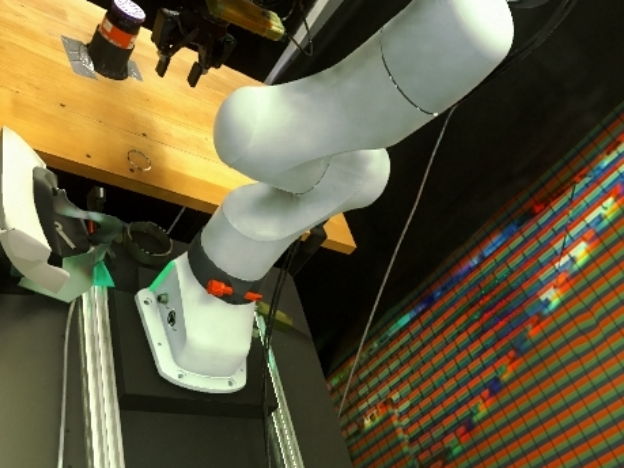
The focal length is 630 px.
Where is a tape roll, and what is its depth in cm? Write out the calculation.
Pixel: (127, 237)
Edges: (128, 226), (167, 258)
Apparent size = √((167 - 128)² + (258 - 226)²) = 50 px
Actual size ≈ 8.5 cm
Distance from the camera = focal length × actual size / apparent size = 630 × 8.5 / 50 = 107.1 cm
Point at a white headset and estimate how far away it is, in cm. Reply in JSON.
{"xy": [23, 216], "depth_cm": 74.0}
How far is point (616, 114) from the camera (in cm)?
134.3
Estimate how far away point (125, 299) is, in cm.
93.3
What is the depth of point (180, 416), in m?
0.919
